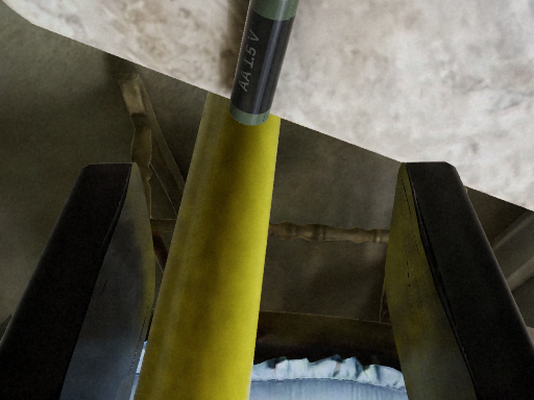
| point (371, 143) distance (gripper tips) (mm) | 156 |
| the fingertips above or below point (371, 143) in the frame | below |
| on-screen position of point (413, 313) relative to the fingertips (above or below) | below |
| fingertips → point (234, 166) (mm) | 350 |
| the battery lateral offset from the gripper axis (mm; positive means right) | -1 |
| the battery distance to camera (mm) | 186 |
